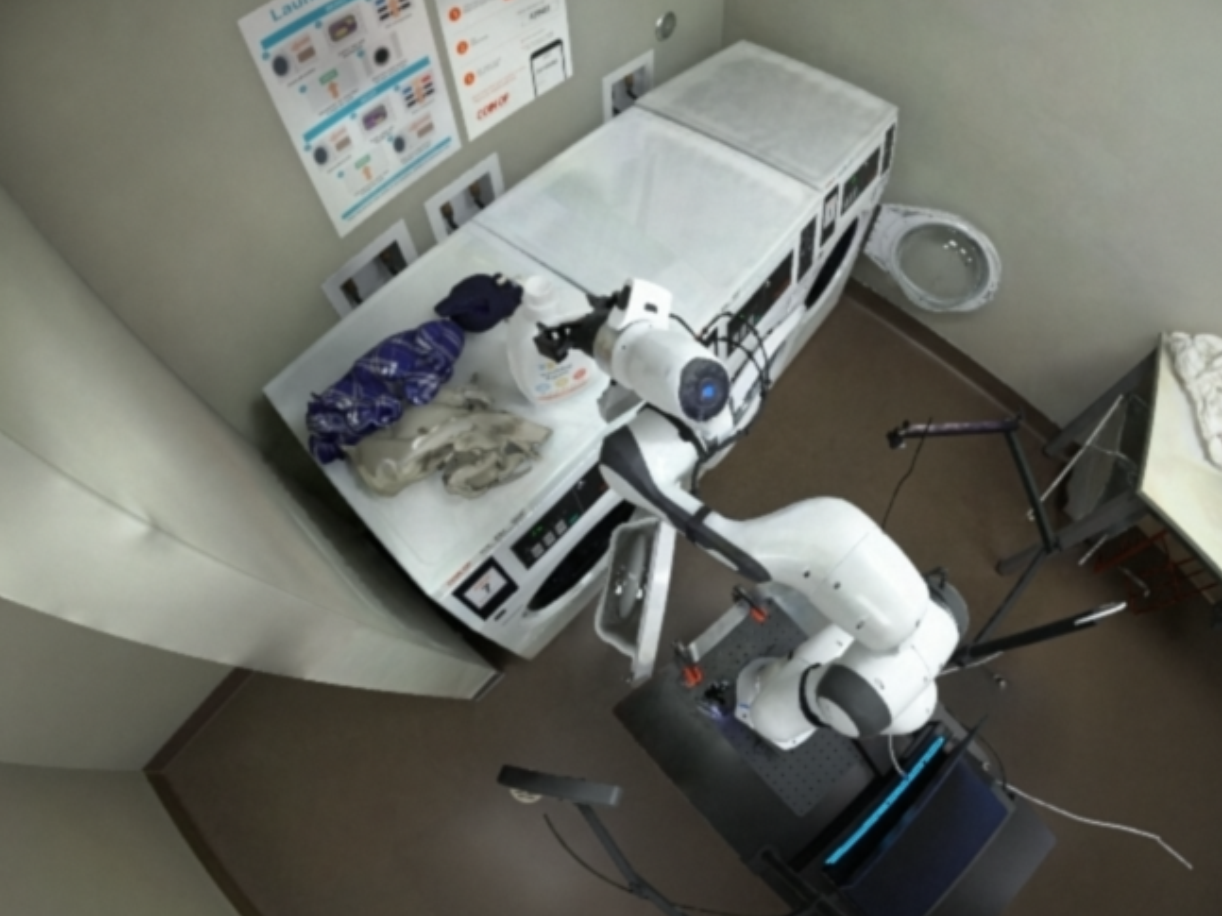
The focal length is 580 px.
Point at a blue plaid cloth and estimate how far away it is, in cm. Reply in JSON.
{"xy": [378, 407], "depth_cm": 102.0}
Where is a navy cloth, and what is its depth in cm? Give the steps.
Location: (495, 293)
Opposite edges: (470, 275), (495, 324)
Span in the image = √((495 − 470)² + (324 − 275)²) = 55 px
Actual span ≈ 11.9 cm
Distance from the camera = focal length × actual span ÷ span in the image = 580 × 11.9 ÷ 55 = 125.5 cm
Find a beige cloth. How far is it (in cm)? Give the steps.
Location: (424, 433)
Opposite edges: (370, 488), (515, 415)
Span in the image = √((515 − 370)² + (488 − 415)²) = 162 px
Actual span ≈ 30.9 cm
Distance from the camera = focal length × actual span ÷ span in the image = 580 × 30.9 ÷ 162 = 110.6 cm
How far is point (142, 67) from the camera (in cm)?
69.3
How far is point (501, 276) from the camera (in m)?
1.180
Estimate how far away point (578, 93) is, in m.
1.637
